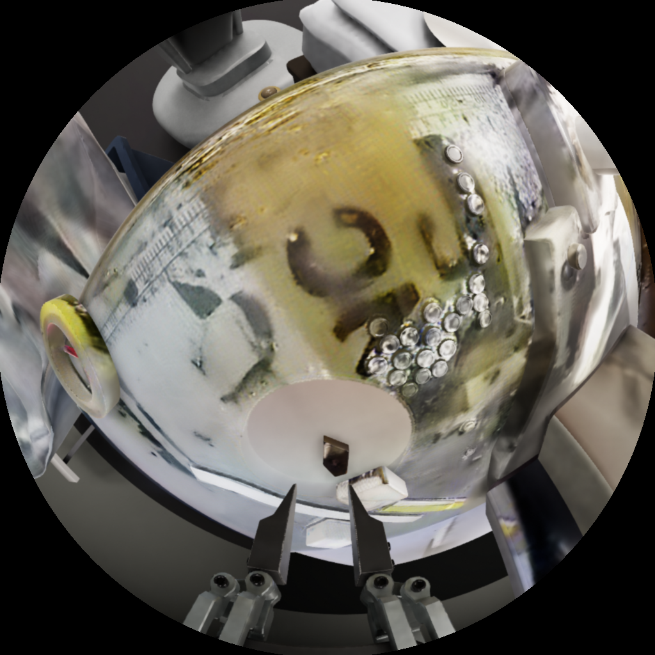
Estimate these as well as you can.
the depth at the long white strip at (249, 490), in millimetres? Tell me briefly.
Looks like 169mm.
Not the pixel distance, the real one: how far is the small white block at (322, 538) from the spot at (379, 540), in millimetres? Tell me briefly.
Around 200mm, point to point.
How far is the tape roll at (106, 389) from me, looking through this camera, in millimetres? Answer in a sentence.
I'd say 112mm.
